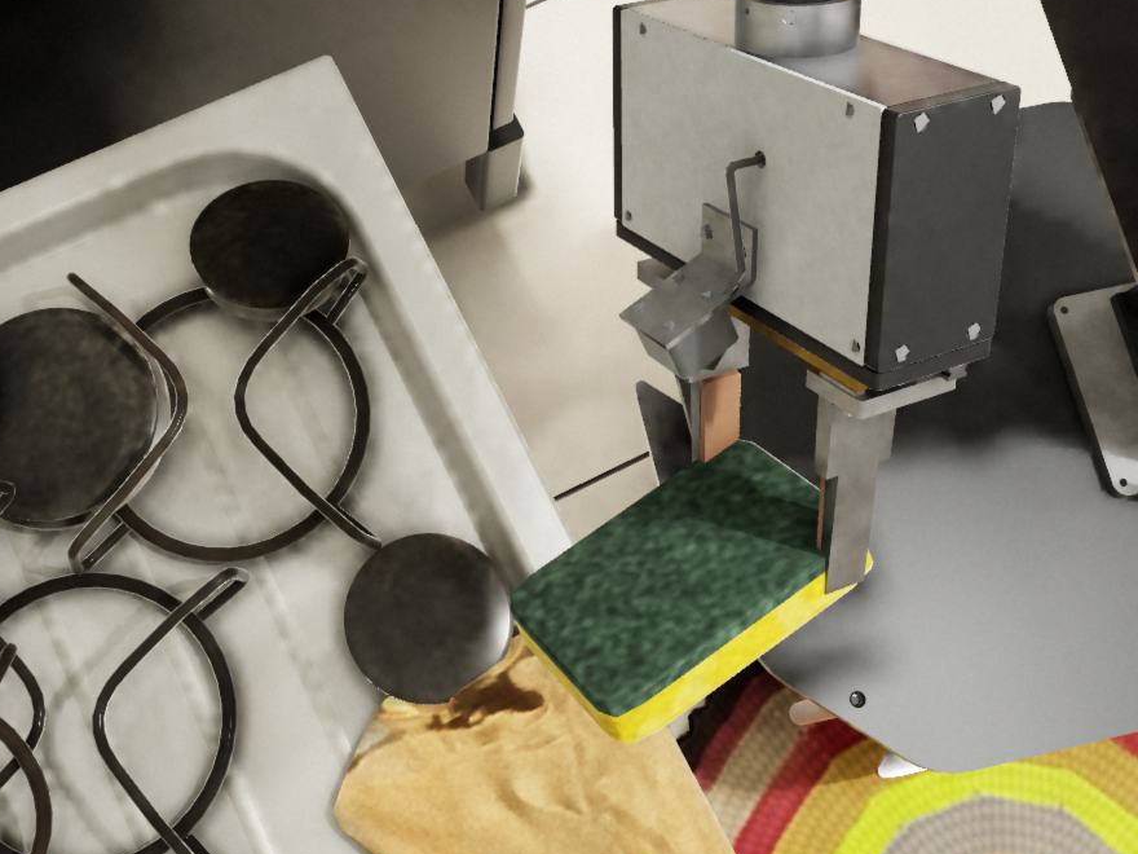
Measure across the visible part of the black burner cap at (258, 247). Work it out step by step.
Physical size ≈ 7.5 cm
Edge pixels: (208, 294), (319, 192)
Apparent size = √((319 - 208)² + (294 - 192)²) = 151 px
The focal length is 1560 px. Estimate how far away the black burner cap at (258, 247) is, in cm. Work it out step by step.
Depth = focal length × physical size / apparent size = 1560 × 7.5 / 151 = 77.5 cm
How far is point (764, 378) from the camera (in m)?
1.276
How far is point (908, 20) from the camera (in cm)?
173.0
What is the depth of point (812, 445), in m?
1.261
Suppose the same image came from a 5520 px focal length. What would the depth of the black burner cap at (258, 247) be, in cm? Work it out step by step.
Depth = focal length × physical size / apparent size = 5520 × 7.5 / 151 = 274.2 cm
